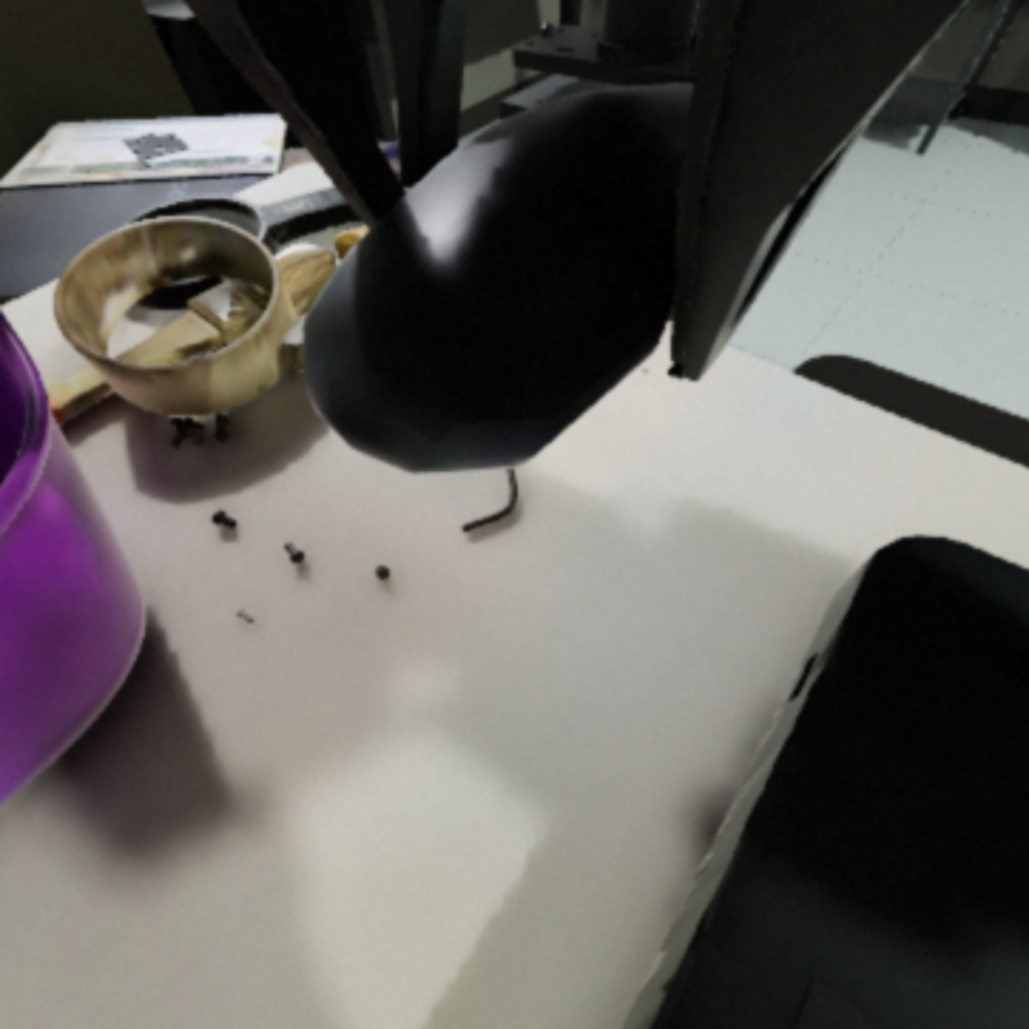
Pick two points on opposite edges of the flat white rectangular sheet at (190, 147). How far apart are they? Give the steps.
Actual span ≈ 26.4 cm
Edge pixels: (23, 157), (283, 143)
Span in pixels = sqrt((283 - 23)^2 + (157 - 143)^2) = 260 px
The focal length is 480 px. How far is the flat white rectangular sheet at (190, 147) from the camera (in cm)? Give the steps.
Distance = focal length * actual span / span in pixels = 480 * 26.4 / 260 = 48.7 cm
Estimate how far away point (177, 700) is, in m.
0.154
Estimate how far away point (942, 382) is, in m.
1.247
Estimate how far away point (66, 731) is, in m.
0.138
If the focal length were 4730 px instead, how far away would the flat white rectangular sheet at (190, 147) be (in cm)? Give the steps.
Distance = focal length * actual span / span in pixels = 4730 * 26.4 / 260 = 480.3 cm
